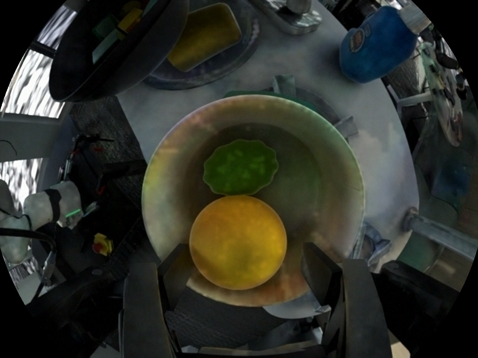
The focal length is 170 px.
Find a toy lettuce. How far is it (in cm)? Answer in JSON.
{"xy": [248, 172], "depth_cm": 10.0}
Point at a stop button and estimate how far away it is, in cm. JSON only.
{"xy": [102, 238], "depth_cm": 47.3}
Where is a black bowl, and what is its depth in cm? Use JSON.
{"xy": [148, 53], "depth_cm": 8.9}
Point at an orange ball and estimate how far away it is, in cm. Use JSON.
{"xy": [231, 228], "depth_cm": 8.4}
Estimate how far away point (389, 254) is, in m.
0.182
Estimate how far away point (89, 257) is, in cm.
54.8
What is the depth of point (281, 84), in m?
0.127
